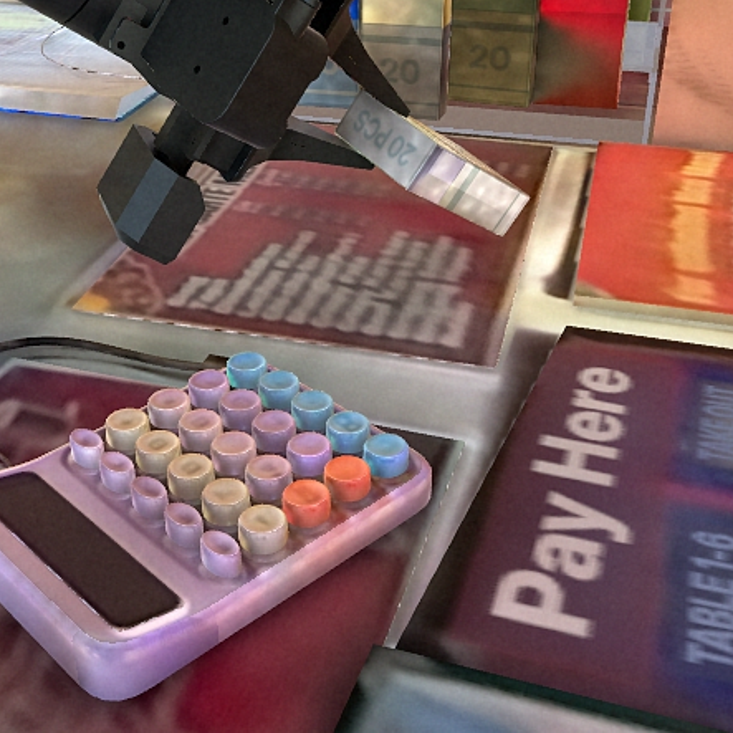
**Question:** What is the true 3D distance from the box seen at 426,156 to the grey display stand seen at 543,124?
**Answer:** about 11 inches

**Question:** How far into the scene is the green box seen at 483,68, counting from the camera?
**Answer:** about 29 inches

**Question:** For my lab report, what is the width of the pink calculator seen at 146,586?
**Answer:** about 6 inches

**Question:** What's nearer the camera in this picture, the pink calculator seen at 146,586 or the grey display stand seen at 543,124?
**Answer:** the pink calculator

